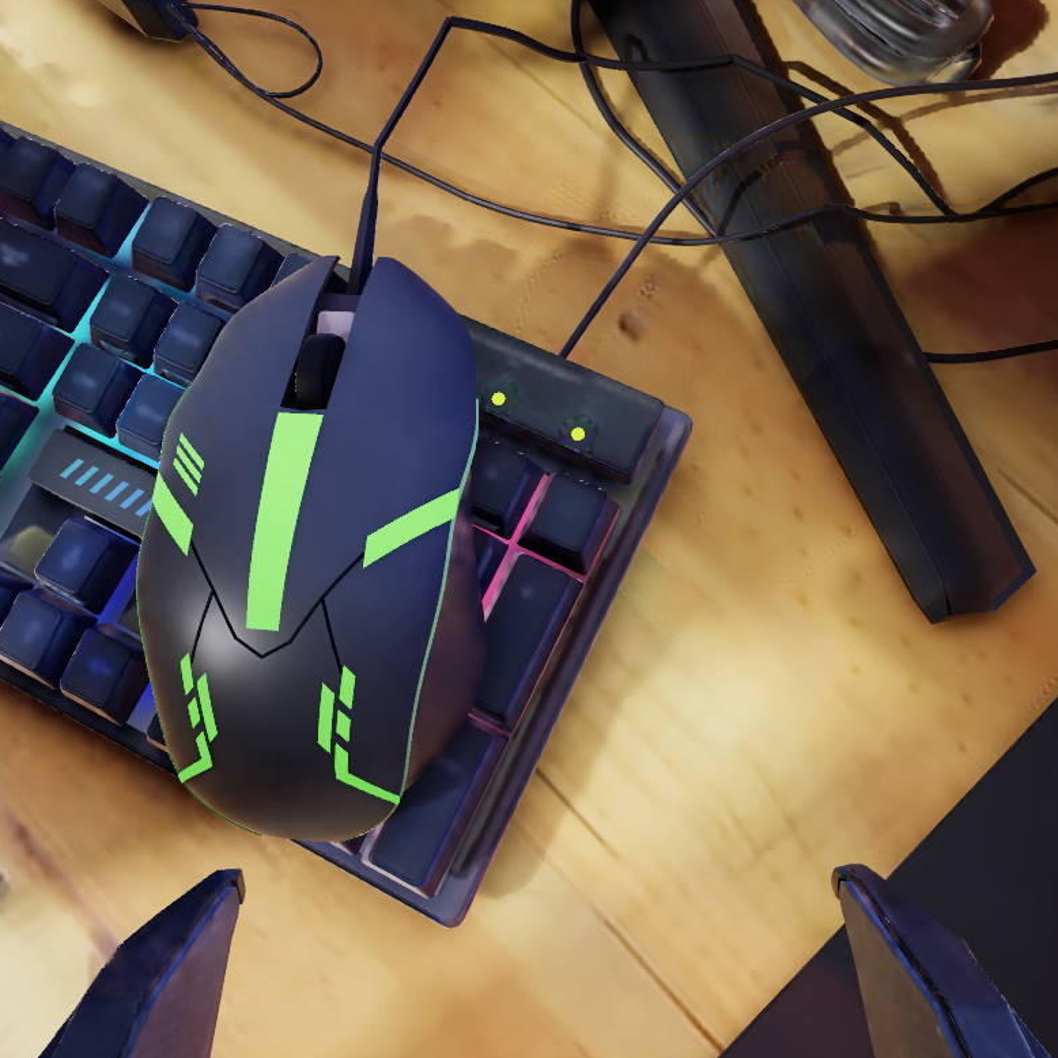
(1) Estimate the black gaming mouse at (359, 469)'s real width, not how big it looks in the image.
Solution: Around 6.4cm
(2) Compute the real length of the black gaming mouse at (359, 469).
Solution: Around 11.7cm
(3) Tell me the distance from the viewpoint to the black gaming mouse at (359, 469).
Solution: Around 16.6cm
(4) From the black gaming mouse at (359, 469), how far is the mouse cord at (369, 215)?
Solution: Around 6.9cm
